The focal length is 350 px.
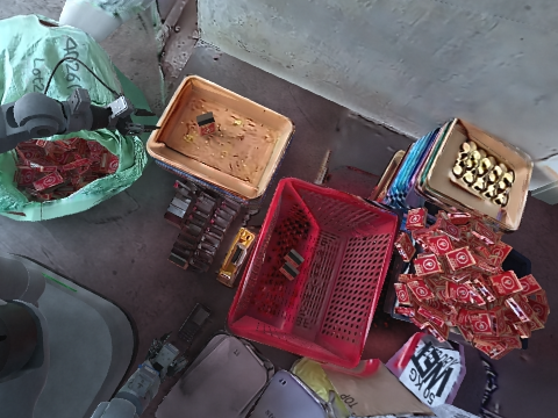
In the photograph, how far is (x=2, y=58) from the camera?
1.060 m

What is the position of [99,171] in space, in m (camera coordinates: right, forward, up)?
(-0.638, 1.262, 0.137)

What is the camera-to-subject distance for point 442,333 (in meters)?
1.094

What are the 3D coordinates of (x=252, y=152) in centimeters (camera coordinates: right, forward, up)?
(-9.3, 125.7, 20.6)

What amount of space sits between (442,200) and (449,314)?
41.8 centimetres

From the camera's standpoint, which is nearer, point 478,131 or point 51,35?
point 51,35

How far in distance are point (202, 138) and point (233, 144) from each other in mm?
108

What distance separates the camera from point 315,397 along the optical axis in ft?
3.705

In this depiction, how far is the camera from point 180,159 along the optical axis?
1.214 m

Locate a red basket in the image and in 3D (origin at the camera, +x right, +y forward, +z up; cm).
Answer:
[283,208], at (1.8, 132.5, 0.4)

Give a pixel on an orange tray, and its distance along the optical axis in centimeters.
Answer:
[234,159], 124.0 centimeters

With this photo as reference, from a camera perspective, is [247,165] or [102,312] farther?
[247,165]

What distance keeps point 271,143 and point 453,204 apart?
2.395 ft

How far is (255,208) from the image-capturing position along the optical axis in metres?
1.274

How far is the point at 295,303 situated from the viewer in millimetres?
1271

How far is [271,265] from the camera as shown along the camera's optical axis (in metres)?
1.296

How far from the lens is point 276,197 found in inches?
45.99

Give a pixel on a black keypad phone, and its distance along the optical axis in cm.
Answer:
(197, 323), 120.1 cm

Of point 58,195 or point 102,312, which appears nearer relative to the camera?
point 102,312

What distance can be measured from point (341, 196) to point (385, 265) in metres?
0.278
